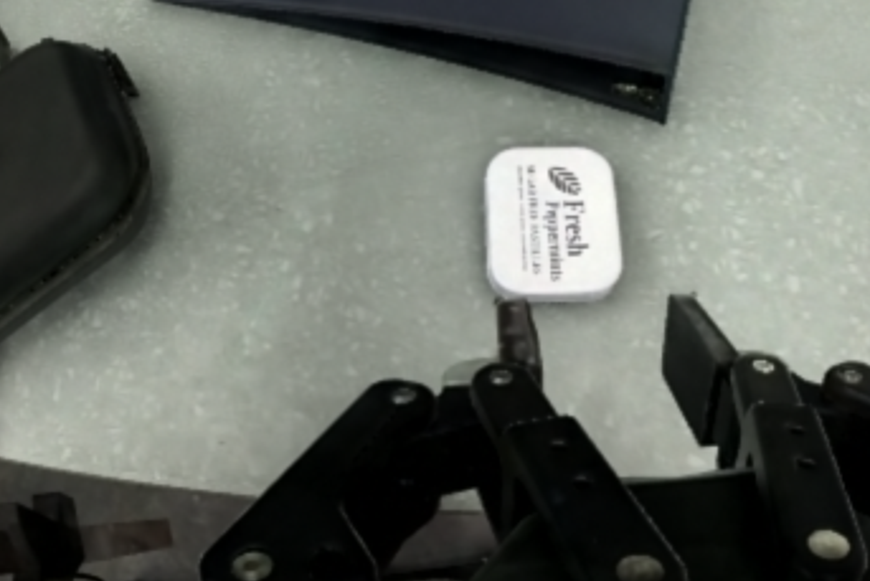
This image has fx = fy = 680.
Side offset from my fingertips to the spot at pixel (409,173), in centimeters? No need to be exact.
left: 6 cm

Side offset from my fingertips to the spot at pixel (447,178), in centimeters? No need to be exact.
left: 4 cm

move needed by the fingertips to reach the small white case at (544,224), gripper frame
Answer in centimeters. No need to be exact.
left: 0 cm, up: 1 cm and forward: 8 cm

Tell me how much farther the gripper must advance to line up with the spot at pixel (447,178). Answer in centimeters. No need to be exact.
around 11 cm

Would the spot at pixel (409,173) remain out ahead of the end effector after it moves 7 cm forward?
yes

